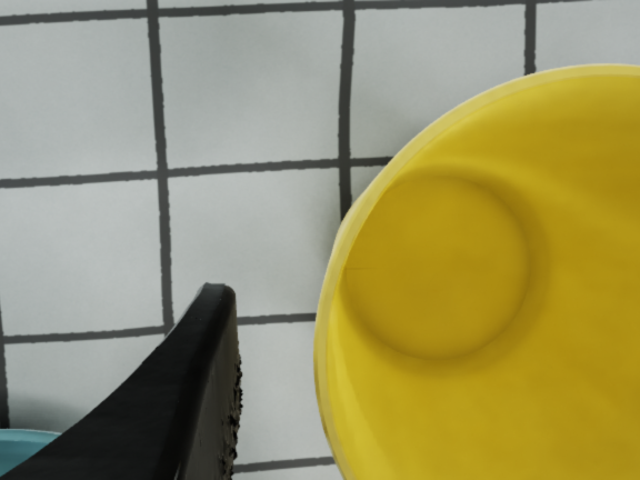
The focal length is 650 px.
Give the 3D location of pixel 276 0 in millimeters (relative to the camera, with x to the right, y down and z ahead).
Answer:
(-11, -59, 160)

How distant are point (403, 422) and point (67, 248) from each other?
93 millimetres

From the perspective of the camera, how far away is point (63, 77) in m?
0.157

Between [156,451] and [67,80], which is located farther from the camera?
[67,80]

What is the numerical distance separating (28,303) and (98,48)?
6.7 centimetres

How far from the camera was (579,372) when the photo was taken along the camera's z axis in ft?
0.468

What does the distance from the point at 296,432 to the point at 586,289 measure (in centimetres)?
8.0

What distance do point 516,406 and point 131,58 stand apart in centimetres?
12.2

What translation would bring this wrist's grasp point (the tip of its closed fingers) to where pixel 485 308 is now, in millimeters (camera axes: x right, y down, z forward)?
(9, 4, 54)

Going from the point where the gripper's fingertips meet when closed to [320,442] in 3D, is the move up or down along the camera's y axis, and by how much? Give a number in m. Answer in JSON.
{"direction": "down", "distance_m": 0.040}

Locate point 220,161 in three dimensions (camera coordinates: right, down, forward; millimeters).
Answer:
(-25, -20, 162)

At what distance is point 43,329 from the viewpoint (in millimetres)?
162

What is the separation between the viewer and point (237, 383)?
103mm

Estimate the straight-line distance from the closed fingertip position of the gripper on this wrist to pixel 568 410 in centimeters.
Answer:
3.5

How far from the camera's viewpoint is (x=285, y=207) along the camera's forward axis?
0.165 m

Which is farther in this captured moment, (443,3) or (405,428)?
(443,3)

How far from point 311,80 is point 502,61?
0.160ft

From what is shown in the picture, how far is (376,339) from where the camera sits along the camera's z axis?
167 millimetres

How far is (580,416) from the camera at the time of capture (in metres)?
0.134

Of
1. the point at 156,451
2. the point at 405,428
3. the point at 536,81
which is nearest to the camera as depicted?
the point at 156,451

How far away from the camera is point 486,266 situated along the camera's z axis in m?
0.168

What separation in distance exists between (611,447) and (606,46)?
10.0 cm

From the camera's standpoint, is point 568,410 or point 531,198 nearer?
point 568,410

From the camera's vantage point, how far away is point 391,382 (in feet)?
0.494

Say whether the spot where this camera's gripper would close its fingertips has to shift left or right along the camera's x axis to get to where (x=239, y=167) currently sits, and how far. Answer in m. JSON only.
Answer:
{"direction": "left", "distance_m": 0.054}

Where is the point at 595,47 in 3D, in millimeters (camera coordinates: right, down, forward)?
(70, -49, 168)

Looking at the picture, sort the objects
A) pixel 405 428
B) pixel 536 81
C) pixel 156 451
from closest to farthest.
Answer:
pixel 156 451
pixel 536 81
pixel 405 428
